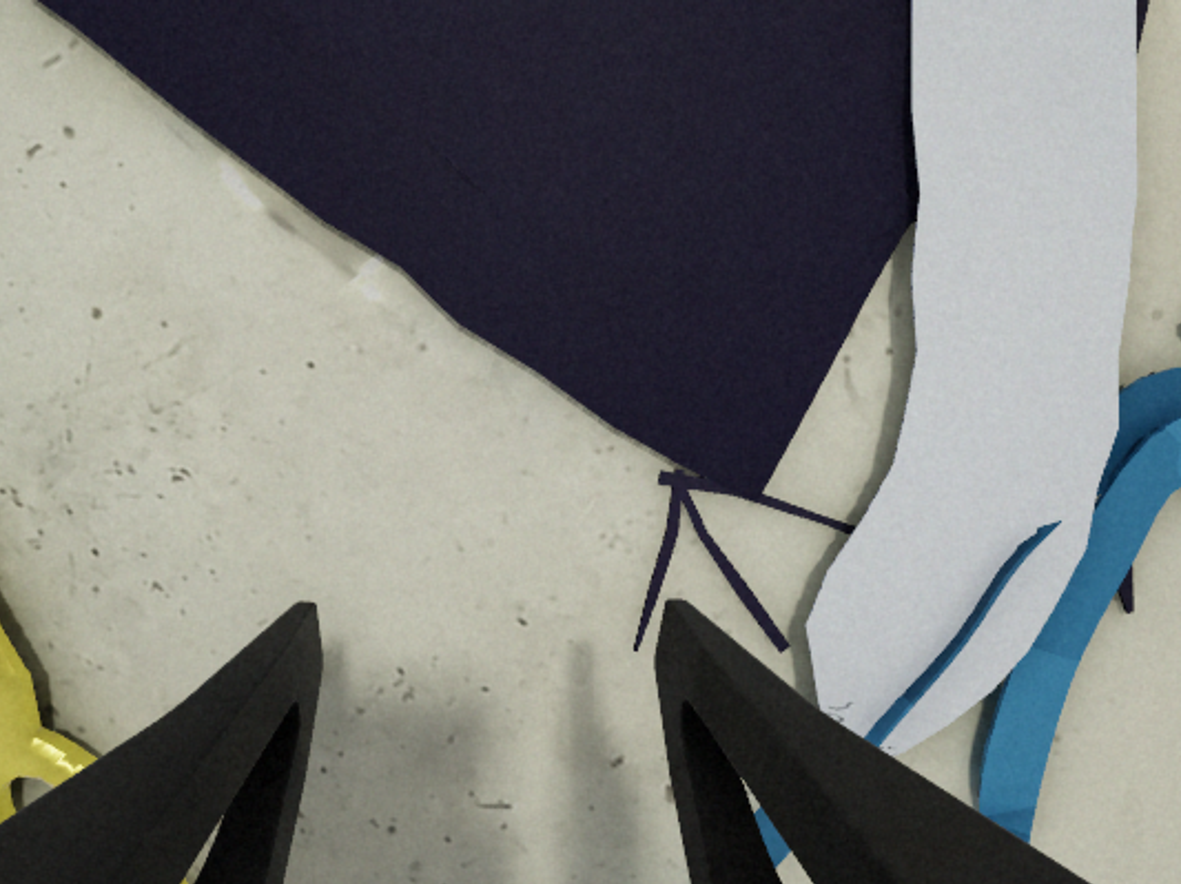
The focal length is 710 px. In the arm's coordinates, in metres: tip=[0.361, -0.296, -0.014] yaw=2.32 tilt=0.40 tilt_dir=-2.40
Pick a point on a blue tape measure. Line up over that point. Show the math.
Blue tape measure: pixel (1031, 710)
Where the gripper would land: (485, 541)
Offset right in the picture ~ 0.131 m
Offset up in the picture ~ -0.037 m
Picture right, in the arm's axes = (cos(yaw), sin(yaw)) = (cos(2.32), sin(2.32)) = (-0.681, 0.732)
Picture up, in the arm's axes = (-sin(yaw), cos(yaw)) = (-0.732, -0.681)
Move = offset right * picture right + offset up * picture up = 0.131 * (-0.681, 0.732) + (-0.037) * (-0.732, -0.681) = (-0.062, 0.121) m
New position = tip + move = (0.361, -0.296) + (-0.062, 0.121) = (0.299, -0.175) m
Distance to move = sqrt((-0.062)**2 + 0.121**2) = 0.136 m
Lined up to begin with (within 0.02 m)? 0.136 >= 0.02, so no
